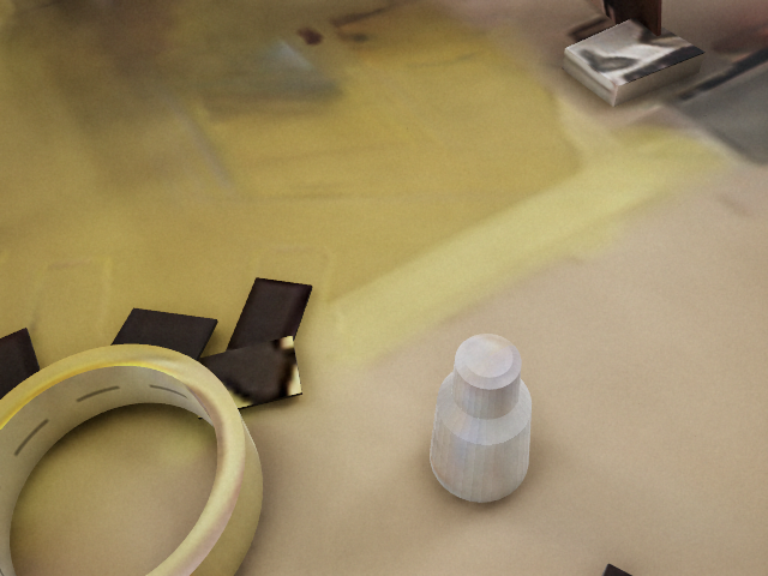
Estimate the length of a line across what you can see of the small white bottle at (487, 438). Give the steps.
Actual size ≈ 2.9 cm
Opposite edges: (432, 432), (529, 444)
Size in the image = √((529 - 432)² + (444 - 432)²) = 98 px
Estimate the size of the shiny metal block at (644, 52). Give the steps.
Actual size ≈ 5.4 cm
Opposite edges: (578, 80), (682, 38)
Size in the image = √((682 - 578)² + (80 - 38)²) = 112 px
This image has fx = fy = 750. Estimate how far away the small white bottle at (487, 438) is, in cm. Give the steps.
Distance from the camera = focal length · actual size / size in the image = 750 · 2.9 / 98 = 22.2 cm
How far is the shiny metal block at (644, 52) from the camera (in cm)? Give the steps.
Distance from the camera = focal length · actual size / size in the image = 750 · 5.4 / 112 = 36.2 cm
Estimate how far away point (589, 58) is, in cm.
35.8
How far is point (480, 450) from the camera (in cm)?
21.3
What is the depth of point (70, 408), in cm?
25.3
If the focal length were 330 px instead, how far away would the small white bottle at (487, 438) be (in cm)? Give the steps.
Distance from the camera = focal length · actual size / size in the image = 330 · 2.9 / 98 = 9.8 cm
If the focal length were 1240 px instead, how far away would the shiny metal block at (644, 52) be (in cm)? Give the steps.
Distance from the camera = focal length · actual size / size in the image = 1240 · 5.4 / 112 = 59.8 cm
